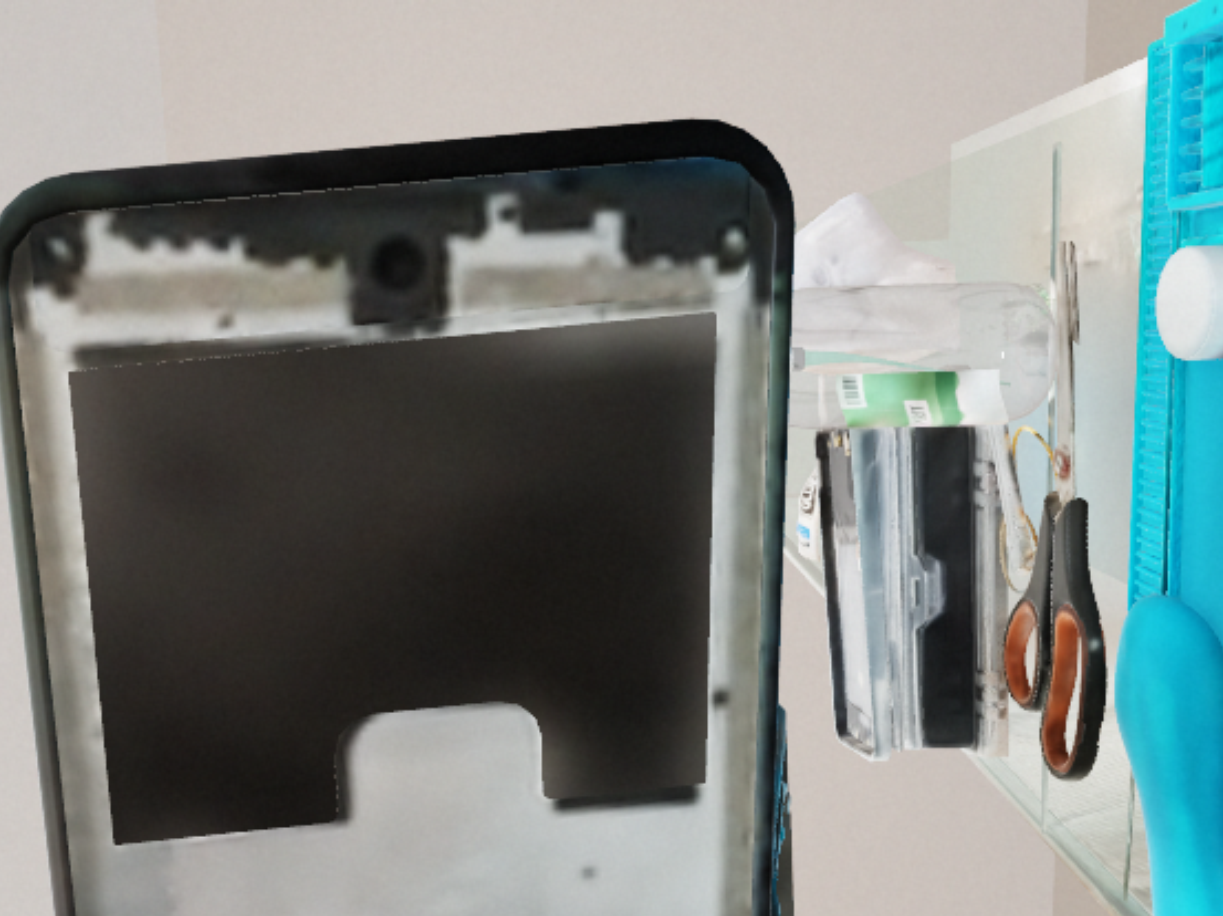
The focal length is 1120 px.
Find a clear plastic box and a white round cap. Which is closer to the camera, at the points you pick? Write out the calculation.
Clear plastic box: at (921, 525), depth ≈ 51.8 cm
White round cap: at (1186, 310), depth ≈ 32.4 cm
Compare the depths: 32.4 < 51.8
Closer: white round cap
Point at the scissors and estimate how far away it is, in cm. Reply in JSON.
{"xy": [1064, 596], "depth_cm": 43.0}
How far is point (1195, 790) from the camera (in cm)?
33.4
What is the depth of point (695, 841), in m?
0.113
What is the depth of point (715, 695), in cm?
11.0
